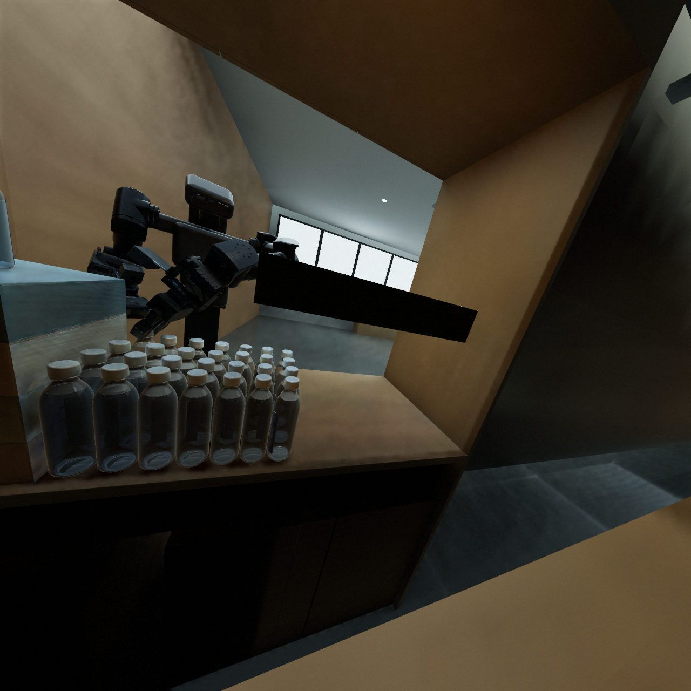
What is the direct line distance between the long black bar at (x=340, y=304) and the water bottle at (x=158, y=445)?
a: 0.81 metres b: 1.50 metres c: 0.43 metres
c
How far does the spot at pixel (x=84, y=486) sit from the spot at pixel (x=99, y=477) in m? Round it.
0.02 metres
Let me know the depth of the long black bar at (x=340, y=304).
a: 0.27 metres b: 0.39 metres c: 0.18 metres
b
At what distance from the camera does the water bottle at (x=158, y=445) appear?
a: 0.39 metres b: 0.60 metres
a
Find the distance between the spot at pixel (x=155, y=13) and the spot at pixel (x=438, y=549).
a: 2.35 metres b: 0.56 metres c: 4.80 metres d: 1.15 metres
a
Find out if the spot at pixel (x=359, y=478) is farther than 0.36 metres from the camera
a: Yes b: No
a
Let me know the depth of the spot at pixel (x=438, y=549).
a: 3.66 metres b: 1.14 metres c: 2.05 metres
b
Compared with the spot at pixel (x=99, y=477), is the spot at pixel (x=521, y=265) closer to the camera?
a: Yes b: No
b
